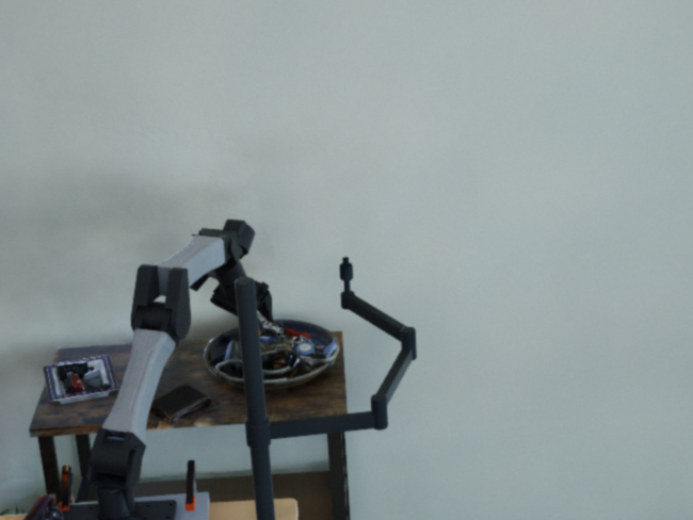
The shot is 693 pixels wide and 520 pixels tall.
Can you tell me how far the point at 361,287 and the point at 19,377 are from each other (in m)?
0.787

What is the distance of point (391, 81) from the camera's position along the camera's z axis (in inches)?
116.04

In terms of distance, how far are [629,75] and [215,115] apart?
85.6cm

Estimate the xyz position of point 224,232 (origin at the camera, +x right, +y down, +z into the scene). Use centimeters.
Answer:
(-23.5, -5.2, 277.5)

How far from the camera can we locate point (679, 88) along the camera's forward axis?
296.2 centimetres

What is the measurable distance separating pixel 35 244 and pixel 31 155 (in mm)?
201

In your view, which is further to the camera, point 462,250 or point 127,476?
point 462,250

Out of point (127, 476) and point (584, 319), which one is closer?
point (127, 476)

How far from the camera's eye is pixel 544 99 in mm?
2968

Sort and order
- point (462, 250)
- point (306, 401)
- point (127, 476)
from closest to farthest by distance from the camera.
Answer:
point (127, 476) < point (306, 401) < point (462, 250)

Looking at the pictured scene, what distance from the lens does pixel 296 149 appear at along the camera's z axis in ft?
9.845

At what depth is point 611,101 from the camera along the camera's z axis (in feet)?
9.747

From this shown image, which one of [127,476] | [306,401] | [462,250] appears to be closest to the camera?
[127,476]

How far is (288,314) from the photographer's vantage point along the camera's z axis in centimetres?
314.9

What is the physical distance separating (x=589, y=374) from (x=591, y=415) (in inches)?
4.08

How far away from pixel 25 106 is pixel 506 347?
116.1cm

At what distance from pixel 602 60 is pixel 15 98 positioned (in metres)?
1.205

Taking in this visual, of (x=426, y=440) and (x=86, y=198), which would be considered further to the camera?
(x=426, y=440)

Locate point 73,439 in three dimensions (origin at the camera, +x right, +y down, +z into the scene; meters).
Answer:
(-0.618, 0.406, 3.259)

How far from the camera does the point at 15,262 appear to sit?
3088mm

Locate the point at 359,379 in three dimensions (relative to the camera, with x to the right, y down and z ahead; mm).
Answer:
(30, 268, 3214)

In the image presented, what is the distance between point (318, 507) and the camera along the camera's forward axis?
3135mm

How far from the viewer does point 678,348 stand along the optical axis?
319.6 cm
